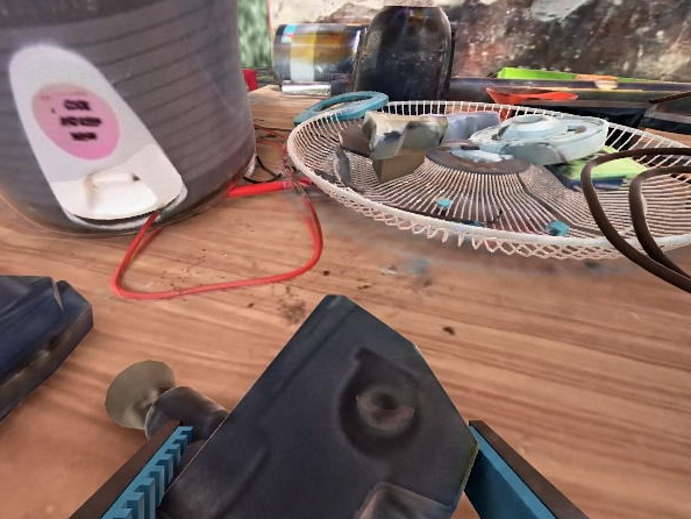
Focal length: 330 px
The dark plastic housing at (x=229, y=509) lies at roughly 0.065 metres from the camera.
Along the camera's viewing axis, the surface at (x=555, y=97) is 0.515 metres out.
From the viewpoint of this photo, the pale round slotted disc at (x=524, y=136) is 0.325 metres away.
